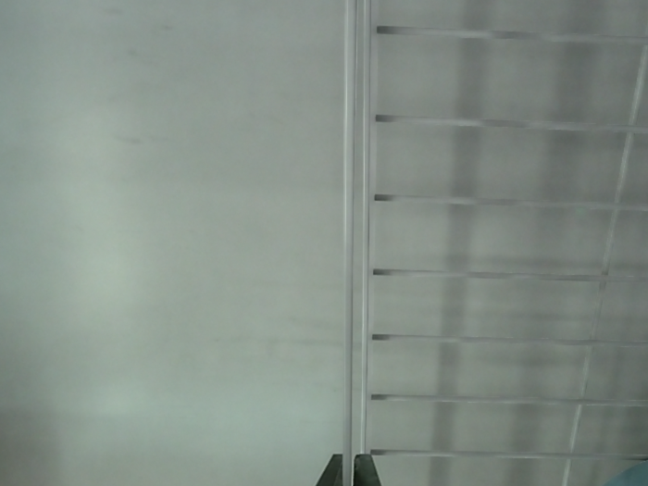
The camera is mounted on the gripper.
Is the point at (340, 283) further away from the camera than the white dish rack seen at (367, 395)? yes
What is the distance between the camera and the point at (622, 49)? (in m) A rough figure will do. 0.17 m
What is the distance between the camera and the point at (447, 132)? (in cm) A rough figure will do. 19 cm
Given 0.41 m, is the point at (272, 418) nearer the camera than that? yes
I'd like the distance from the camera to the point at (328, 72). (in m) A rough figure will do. 0.19 m
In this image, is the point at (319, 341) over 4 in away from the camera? yes
